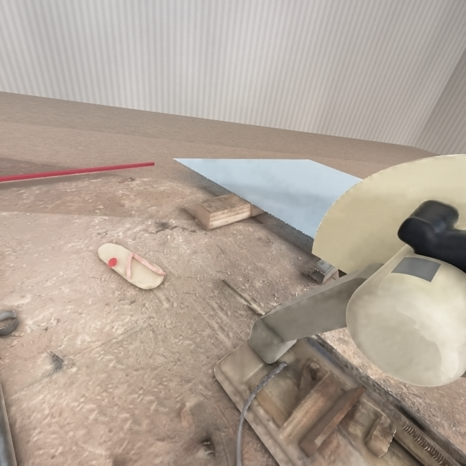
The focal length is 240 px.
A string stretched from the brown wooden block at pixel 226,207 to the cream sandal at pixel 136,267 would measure 44.5 cm.
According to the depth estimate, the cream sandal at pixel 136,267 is 71.1 cm from the camera.
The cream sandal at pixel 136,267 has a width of 8.2 cm.
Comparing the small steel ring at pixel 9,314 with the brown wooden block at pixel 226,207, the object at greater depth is the brown wooden block.
